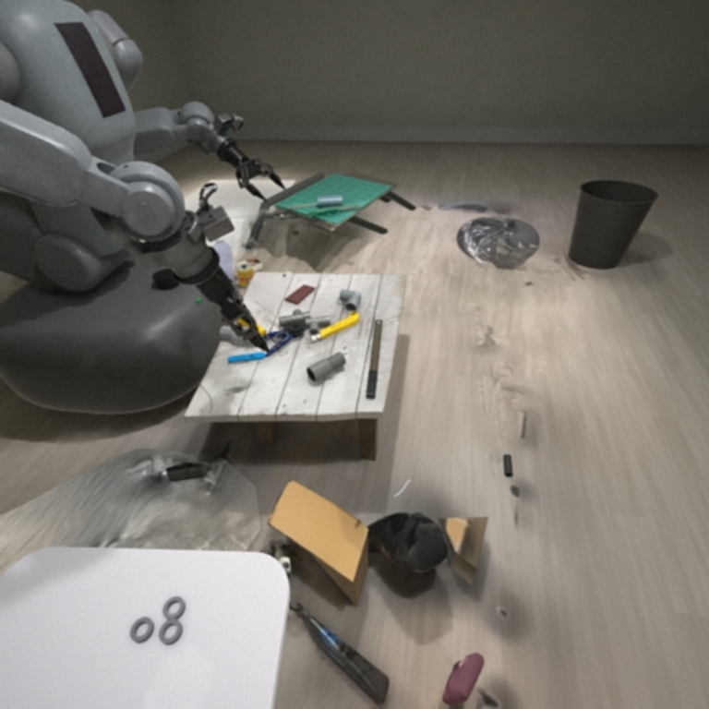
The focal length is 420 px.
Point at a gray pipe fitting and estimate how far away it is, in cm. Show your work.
Pixel: (327, 368)
Edge pixels: (308, 376), (344, 357)
Span in pixels = √((344 - 308)² + (376 - 357)²) = 41 px
True span ≈ 8.2 cm
Depth = focal length · true span / span in pixels = 420 · 8.2 / 41 = 84.0 cm
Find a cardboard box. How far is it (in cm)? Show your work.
Pixel: (337, 529)
Edge pixels: (281, 492), (367, 571)
Span in pixels = √((367 - 281)² + (571 - 492)²) = 117 px
True span ≈ 20.3 cm
Depth = focal length · true span / span in pixels = 420 · 20.3 / 117 = 72.9 cm
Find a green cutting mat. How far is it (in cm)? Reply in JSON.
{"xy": [360, 194], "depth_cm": 165.3}
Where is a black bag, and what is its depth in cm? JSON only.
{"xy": [390, 533], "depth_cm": 70.9}
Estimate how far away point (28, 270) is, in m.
1.029
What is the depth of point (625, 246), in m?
1.538
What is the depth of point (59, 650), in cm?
50.3
